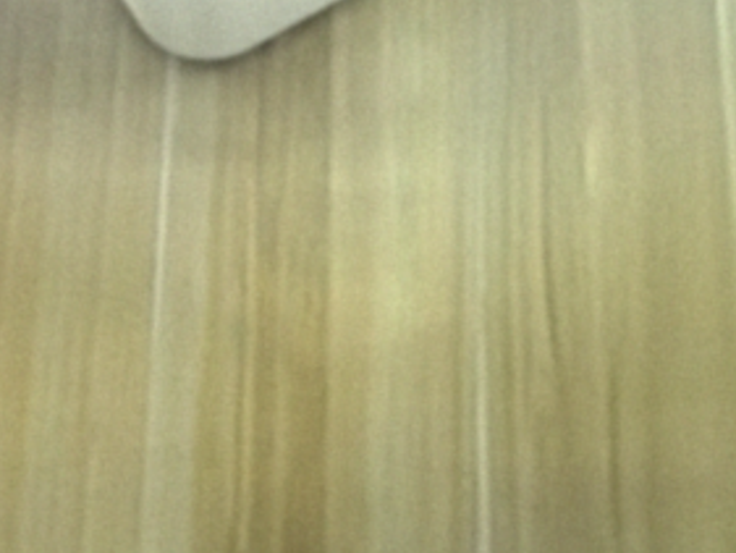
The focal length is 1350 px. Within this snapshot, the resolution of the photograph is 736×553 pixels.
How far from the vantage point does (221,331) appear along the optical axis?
682 mm

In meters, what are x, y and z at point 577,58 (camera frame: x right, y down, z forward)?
(0.112, -0.117, 0.713)

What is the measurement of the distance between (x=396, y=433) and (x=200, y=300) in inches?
4.72

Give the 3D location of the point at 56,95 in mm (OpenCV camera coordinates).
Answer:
(-164, -95, 716)

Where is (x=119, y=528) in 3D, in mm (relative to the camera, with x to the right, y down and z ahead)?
(-119, 120, 660)

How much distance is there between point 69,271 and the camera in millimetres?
692

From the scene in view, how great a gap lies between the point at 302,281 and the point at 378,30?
0.144 m

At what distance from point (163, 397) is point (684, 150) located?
296 mm

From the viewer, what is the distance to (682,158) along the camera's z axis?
0.698 metres

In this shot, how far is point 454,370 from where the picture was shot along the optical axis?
2.209 feet

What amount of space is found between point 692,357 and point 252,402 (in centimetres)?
22.1

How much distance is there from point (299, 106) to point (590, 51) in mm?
159

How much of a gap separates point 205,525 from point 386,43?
0.266 m

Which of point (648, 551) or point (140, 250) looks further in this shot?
point (140, 250)

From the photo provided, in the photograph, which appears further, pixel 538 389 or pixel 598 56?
pixel 598 56

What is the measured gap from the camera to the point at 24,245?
69.6 centimetres

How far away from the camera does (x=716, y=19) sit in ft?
2.352

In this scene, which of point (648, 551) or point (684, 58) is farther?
point (684, 58)

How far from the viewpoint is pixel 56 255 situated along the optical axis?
0.694m

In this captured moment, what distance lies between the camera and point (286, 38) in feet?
2.366

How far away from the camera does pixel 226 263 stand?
69.1cm
